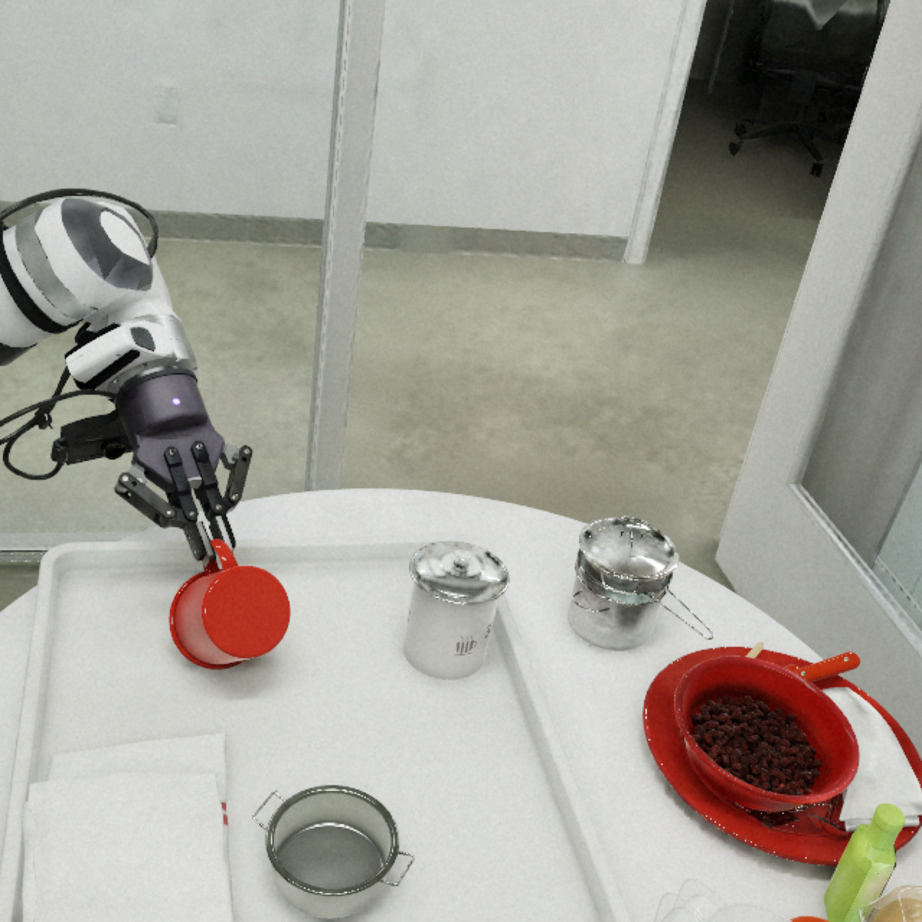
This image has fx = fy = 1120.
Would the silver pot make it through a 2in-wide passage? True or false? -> False.
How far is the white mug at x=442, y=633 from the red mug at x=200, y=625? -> 8.5in.
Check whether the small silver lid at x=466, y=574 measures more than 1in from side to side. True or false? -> True.
